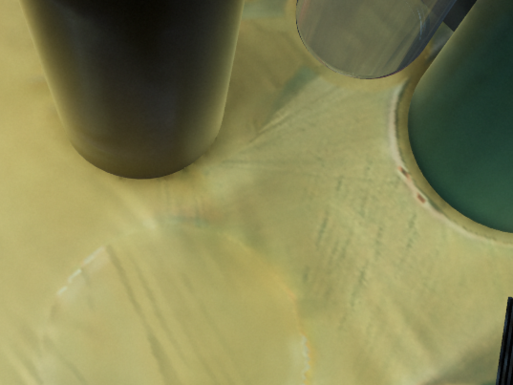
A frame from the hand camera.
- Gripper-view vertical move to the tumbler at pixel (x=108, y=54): Up.
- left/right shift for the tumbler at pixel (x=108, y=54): Left 3.1 cm.
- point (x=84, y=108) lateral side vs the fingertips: Left.
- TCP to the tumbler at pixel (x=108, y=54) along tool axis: 11.7 cm.
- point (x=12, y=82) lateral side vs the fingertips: Left.
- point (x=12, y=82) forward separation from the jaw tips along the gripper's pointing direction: 22.7 cm.
